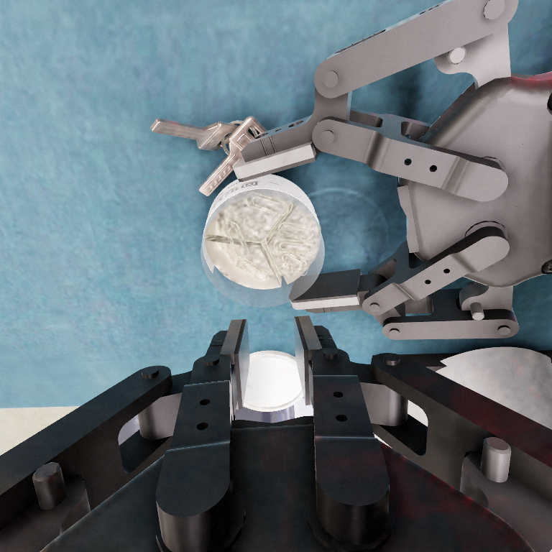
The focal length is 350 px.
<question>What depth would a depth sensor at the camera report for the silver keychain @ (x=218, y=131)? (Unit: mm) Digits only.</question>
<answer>158</answer>
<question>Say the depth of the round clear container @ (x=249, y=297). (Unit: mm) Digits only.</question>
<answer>183</answer>
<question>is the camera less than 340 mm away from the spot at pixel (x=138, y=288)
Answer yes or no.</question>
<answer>Yes</answer>
